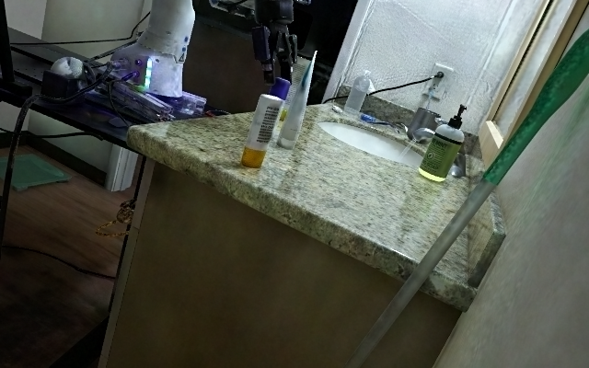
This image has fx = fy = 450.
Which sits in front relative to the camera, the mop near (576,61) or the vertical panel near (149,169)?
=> the mop
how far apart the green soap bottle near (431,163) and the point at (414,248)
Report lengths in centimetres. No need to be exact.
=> approx. 47 centimetres
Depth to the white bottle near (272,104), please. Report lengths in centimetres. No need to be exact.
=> approx. 68 centimetres
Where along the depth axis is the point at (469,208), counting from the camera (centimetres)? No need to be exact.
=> approx. 52 centimetres
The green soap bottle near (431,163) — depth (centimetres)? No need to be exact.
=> approx. 105 centimetres
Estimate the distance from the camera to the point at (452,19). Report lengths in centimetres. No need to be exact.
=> approx. 159 centimetres
